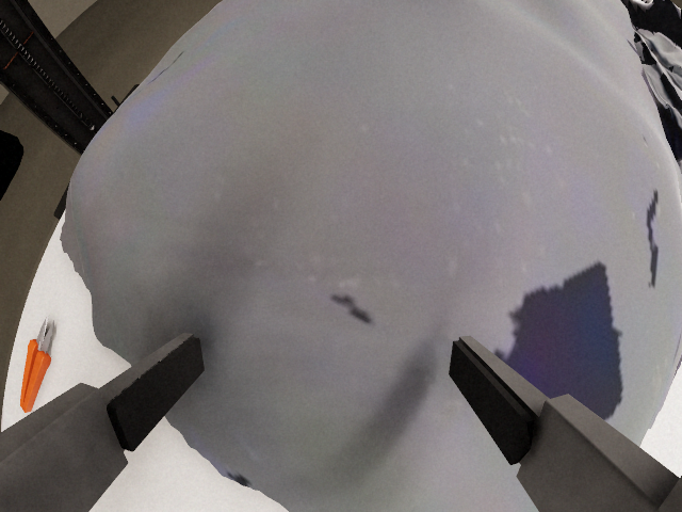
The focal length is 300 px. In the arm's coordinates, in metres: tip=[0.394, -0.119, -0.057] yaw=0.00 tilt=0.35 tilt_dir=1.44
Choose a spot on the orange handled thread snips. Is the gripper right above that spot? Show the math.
Orange handled thread snips: at (30, 380)
Spot straight below the gripper: (323, 357)
Error right in the picture ≈ -0.243 m
Error up in the picture ≈ -0.055 m
Picture right, in the arm's axes = (cos(yaw), sin(yaw)) = (cos(0.00), sin(0.00)) = (1.000, 0.000)
Picture up, in the arm's axes = (-sin(yaw), cos(yaw)) = (0.000, 1.000)
Move = error right × picture right + error up × picture up = -0.243 × (1.000, 0.000) + (-0.055) × (0.000, 1.000) = (-0.243, -0.055) m
Goal = tip + move = (0.394, -0.119) + (-0.243, -0.055) = (0.151, -0.174) m
Length of the move = √((-0.243)² + (-0.055)²) = 0.249 m
Lined up (within 0.02 m)? 0.249 ≥ 0.02, so no
